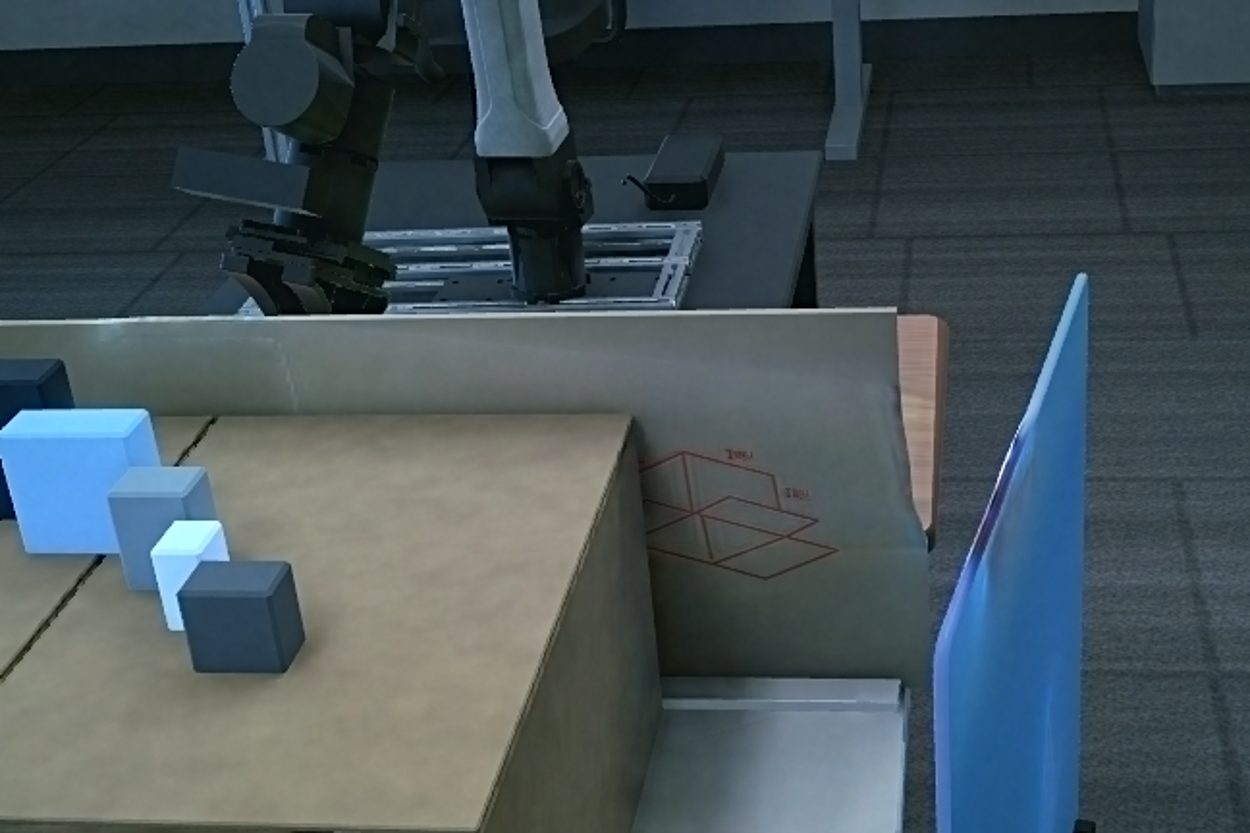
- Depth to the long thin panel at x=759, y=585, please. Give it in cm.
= 111.8
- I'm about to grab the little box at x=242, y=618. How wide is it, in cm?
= 5.3
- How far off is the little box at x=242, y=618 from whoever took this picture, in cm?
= 82.5
